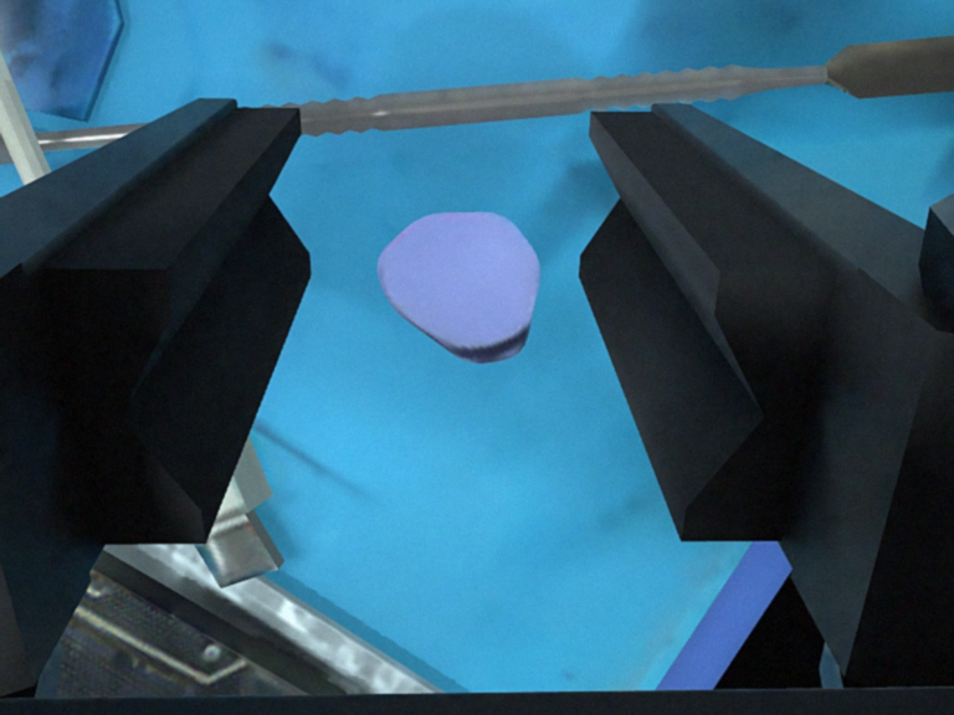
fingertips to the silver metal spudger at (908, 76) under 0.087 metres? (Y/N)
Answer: Y
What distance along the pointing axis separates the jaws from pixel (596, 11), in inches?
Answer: around 0.9 inches
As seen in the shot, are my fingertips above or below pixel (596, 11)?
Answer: below
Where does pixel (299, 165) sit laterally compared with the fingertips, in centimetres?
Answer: left 2.0 centimetres
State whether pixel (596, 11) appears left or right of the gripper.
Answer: right
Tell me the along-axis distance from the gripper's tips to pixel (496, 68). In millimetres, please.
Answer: around 20 millimetres
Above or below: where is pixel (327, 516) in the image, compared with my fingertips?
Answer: below
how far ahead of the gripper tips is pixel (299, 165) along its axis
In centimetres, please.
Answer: around 1.4 centimetres
